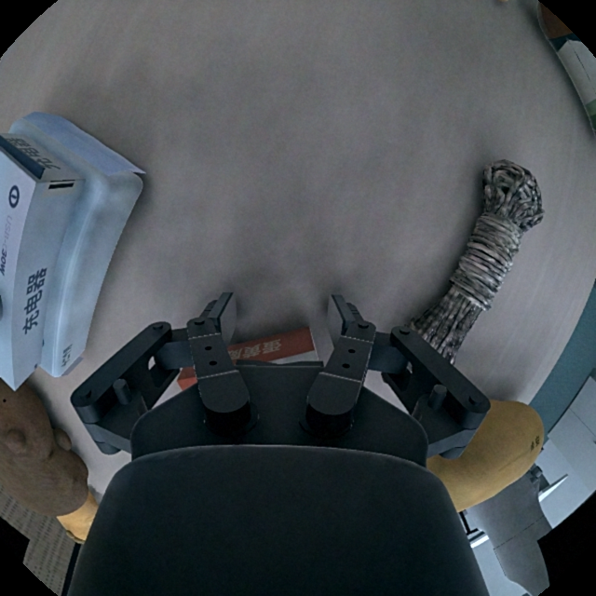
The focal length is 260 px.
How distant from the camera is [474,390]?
7.1 centimetres

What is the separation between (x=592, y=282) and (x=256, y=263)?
0.398m

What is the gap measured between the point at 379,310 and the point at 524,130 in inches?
7.46

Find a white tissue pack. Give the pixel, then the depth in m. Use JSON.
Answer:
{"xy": [67, 293], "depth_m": 0.103}

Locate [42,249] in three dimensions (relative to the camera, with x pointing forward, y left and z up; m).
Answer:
(0.076, 0.113, 0.022)

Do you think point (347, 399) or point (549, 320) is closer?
point (347, 399)

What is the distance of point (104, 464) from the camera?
22.9cm

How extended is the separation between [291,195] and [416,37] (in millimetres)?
141

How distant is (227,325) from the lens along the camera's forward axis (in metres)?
0.135

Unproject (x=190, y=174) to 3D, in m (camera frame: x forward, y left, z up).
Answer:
(0.126, 0.059, 0.068)

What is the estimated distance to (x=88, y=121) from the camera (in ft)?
0.335

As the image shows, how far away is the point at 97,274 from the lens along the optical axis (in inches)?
4.96

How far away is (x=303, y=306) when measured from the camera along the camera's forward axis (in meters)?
0.162

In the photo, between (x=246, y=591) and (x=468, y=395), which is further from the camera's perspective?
(x=468, y=395)

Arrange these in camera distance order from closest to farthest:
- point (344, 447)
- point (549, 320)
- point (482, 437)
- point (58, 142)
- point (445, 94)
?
1. point (344, 447)
2. point (58, 142)
3. point (445, 94)
4. point (482, 437)
5. point (549, 320)

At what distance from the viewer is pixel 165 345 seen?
0.102 metres

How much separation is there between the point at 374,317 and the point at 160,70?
0.208 meters

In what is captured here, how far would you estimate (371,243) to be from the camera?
0.149m
